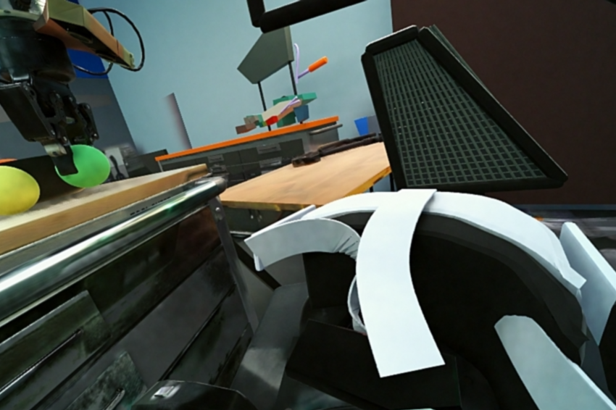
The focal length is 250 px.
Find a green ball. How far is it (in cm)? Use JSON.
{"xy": [93, 166], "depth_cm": 34.1}
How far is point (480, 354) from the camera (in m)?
0.141
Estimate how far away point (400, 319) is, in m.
0.116
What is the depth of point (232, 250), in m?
0.483
